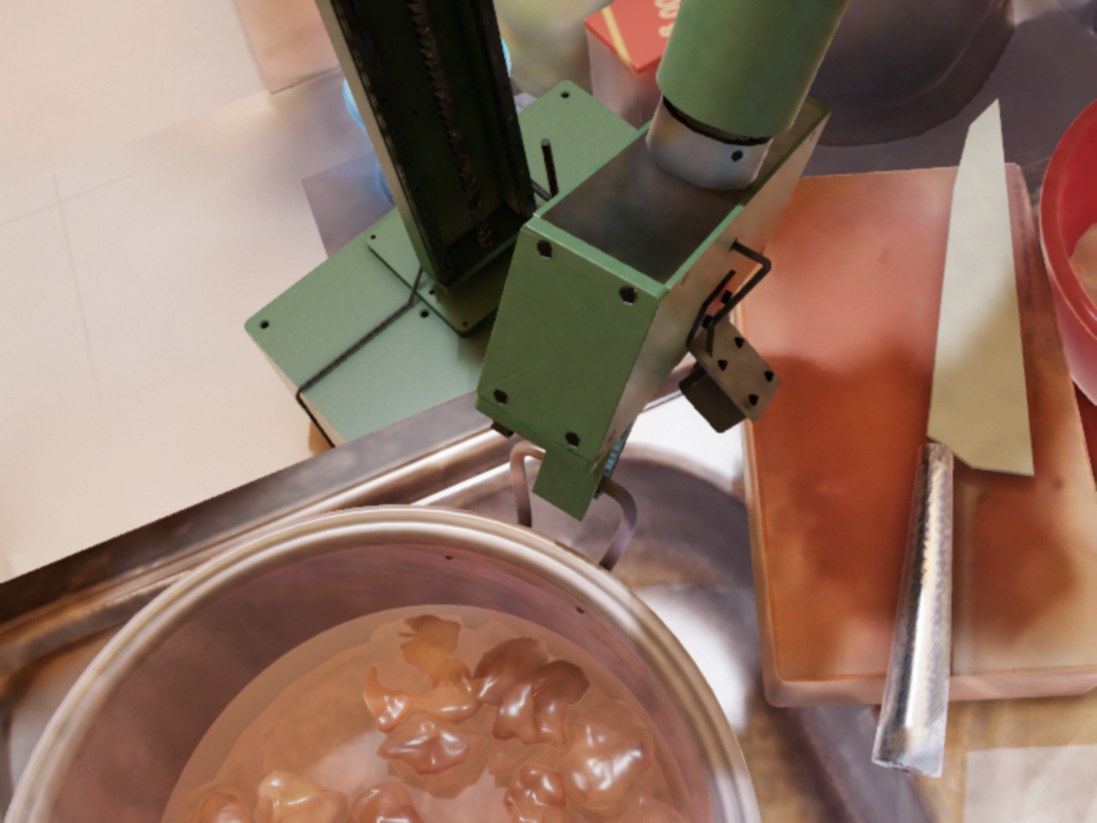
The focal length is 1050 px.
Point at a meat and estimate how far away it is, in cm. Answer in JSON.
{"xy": [523, 667], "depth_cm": 52.9}
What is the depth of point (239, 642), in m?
0.507
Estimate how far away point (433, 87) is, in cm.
94.2
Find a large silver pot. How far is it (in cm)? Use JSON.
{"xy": [302, 642], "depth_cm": 55.1}
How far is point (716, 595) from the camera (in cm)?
59.0
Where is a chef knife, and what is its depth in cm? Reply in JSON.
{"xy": [910, 712], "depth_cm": 40.1}
